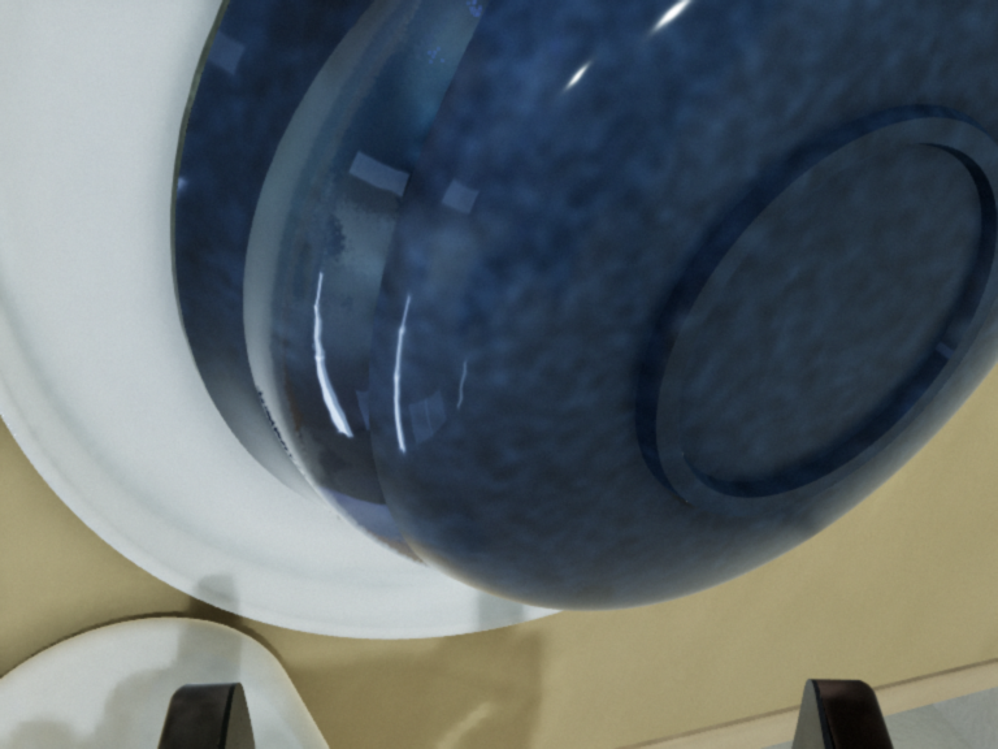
Looking down from my wrist, is point (604,372) off to my left? no
Would the gripper still be short of point (747,604) after advancing 350 mm in the direction it points? no
Does the end effector need a leftward or rightward shift to align with point (747,604)? right
What about point (500,416), within 23 mm of the jaw tips? no
